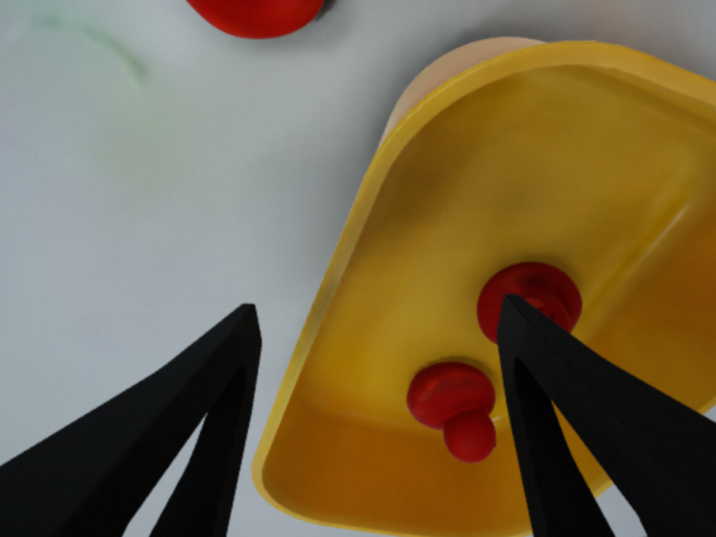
the red rubber duck near (x=459, y=390), width
Give it in cm. Roughly is fine. Return JSON.
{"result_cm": 5}
How far is the red rubber duck near (x=459, y=390) from me, looking through this camera, in cm? Roughly is fine. Return JSON.
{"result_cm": 24}
